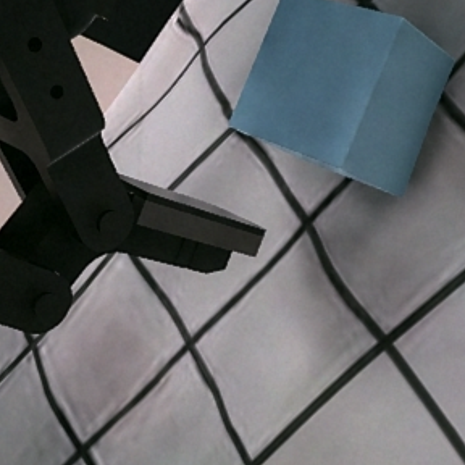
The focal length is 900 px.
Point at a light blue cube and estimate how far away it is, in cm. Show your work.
Location: (325, 67)
Edges: (258, 51), (431, 119)
Size in the image = √((431 − 258)² + (119 − 51)²) = 186 px
Real size ≈ 4.3 cm
Distance from the camera = focal length × real size / size in the image = 900 × 4.3 / 186 = 20.8 cm
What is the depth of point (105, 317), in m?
0.260
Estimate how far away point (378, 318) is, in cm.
21.1
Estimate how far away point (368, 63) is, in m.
0.193
